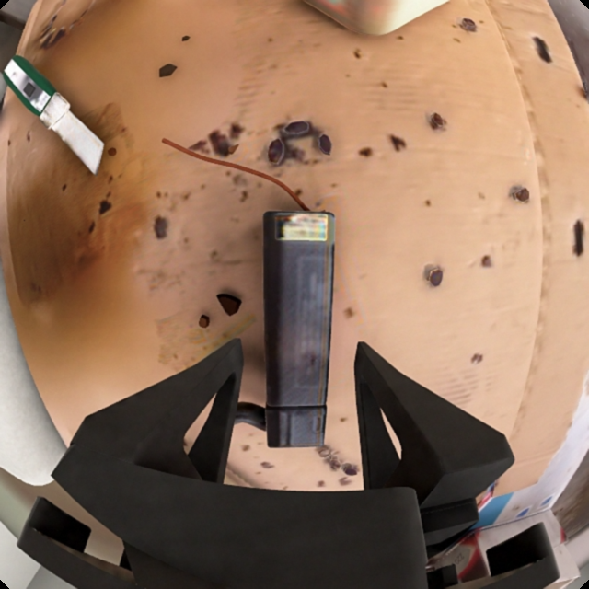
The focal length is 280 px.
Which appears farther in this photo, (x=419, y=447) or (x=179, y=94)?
(x=179, y=94)

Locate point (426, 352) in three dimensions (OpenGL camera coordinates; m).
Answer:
(0.075, -0.033, -0.146)

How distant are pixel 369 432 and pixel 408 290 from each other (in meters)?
0.076

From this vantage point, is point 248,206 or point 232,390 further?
point 248,206

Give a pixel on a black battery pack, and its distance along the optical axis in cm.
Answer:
(307,306), 10.9 cm

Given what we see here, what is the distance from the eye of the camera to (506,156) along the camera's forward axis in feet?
0.382

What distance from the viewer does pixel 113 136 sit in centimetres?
12.5

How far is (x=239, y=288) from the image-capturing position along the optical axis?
0.142m

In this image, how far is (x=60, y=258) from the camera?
144 millimetres

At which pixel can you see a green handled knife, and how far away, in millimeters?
[58,112], 111 millimeters

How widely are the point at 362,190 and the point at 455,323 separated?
0.292 feet

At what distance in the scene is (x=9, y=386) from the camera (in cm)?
15.8

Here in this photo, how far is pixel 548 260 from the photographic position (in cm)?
12.8

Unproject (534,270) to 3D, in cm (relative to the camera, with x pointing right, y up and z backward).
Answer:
(14.9, 1.5, -13.0)

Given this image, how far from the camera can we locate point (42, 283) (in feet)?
0.489

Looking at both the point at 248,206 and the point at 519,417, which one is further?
the point at 519,417

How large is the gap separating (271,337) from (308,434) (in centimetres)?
5.3

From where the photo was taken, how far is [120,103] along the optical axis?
0.392ft

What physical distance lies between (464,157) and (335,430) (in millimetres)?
175
